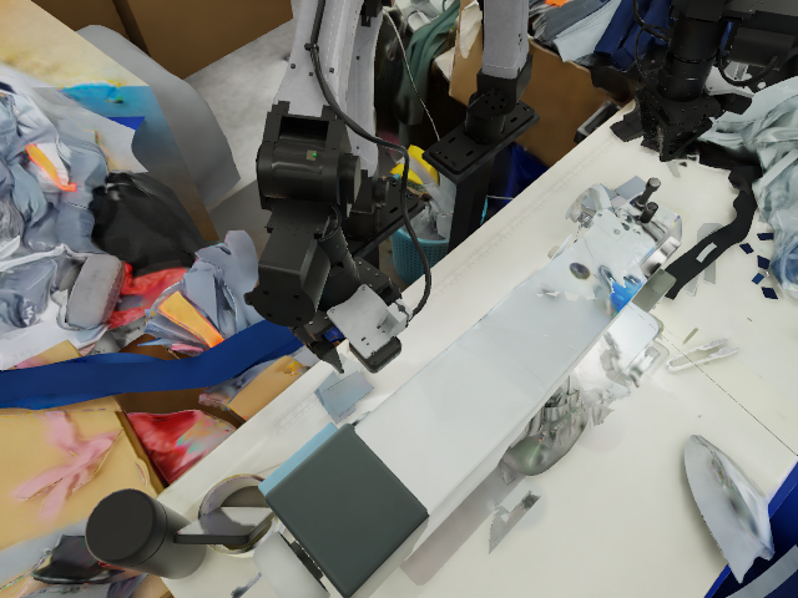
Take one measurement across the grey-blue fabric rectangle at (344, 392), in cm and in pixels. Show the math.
Physical span ~ 5.7 cm
Opposite edges: (330, 404), (363, 377)
Span in the image = sqrt((363 - 330)**2 + (404 - 377)**2) = 43 px
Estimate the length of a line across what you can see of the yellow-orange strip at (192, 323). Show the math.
Physical span ~ 9.1 cm
Opposite edges: (167, 299), (214, 345)
Span in the image = sqrt((214 - 167)**2 + (345 - 299)**2) = 66 px
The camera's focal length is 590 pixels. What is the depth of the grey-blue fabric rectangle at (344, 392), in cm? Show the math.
Distance from the camera = focal length * physical span / span in the image = 590 * 5.7 / 43 = 78.2 cm
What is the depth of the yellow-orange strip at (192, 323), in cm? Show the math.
Distance from the camera = focal length * physical span / span in the image = 590 * 9.1 / 66 = 81.3 cm
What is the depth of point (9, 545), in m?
0.713
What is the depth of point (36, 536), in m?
0.720
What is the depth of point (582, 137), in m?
1.082
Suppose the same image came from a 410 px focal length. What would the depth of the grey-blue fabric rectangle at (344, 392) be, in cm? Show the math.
Distance from the camera = focal length * physical span / span in the image = 410 * 5.7 / 43 = 54.3 cm
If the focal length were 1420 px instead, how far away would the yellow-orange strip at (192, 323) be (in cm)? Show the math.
Distance from the camera = focal length * physical span / span in the image = 1420 * 9.1 / 66 = 195.8 cm
